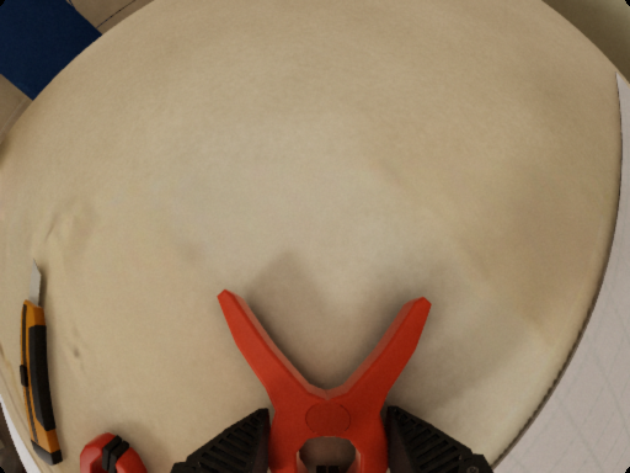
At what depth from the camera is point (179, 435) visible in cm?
11.0

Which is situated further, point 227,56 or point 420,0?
point 420,0

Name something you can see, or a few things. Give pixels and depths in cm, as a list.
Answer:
- orange spring clamp (289, 421): 9.4 cm

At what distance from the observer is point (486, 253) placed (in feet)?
0.45

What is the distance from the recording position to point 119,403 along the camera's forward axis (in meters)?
0.11

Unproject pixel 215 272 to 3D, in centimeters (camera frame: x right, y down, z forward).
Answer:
(-5.3, 1.9, 13.6)

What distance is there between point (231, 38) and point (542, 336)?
34.3cm

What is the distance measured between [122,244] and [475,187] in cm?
22.9

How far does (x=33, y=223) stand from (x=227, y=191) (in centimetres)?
20.5

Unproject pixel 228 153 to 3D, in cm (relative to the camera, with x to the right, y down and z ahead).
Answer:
(-5.4, -5.2, 15.7)

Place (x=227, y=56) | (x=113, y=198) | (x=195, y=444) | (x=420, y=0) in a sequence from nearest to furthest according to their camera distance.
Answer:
(x=195, y=444)
(x=113, y=198)
(x=227, y=56)
(x=420, y=0)

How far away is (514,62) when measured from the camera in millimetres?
194

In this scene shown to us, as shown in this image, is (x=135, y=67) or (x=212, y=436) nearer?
(x=212, y=436)

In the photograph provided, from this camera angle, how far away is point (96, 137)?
16.8cm

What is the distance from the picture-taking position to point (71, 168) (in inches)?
6.31

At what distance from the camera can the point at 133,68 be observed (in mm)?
192

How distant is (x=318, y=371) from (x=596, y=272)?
230 mm

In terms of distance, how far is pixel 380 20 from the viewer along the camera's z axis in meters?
0.20
